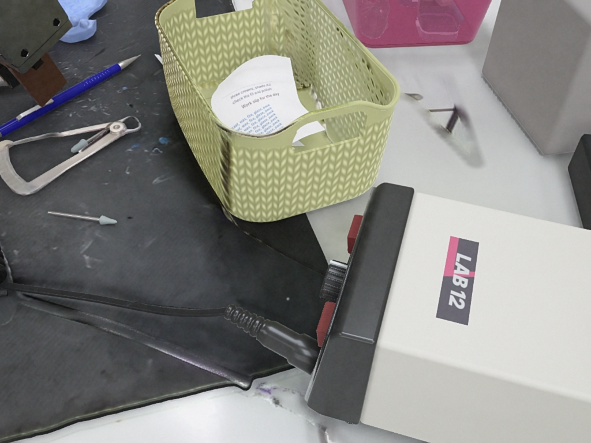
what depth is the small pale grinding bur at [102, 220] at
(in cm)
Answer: About 42.2 centimeters.
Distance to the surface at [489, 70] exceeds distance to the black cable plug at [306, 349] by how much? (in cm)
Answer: The surface at [489, 70] is farther by 22.4 centimeters.
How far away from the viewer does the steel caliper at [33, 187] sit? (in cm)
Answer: I'd estimate 44.3 centimeters.
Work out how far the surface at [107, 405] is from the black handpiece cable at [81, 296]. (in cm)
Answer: Somewhere around 6.6 centimeters.
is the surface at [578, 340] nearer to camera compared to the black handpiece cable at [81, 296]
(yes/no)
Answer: yes
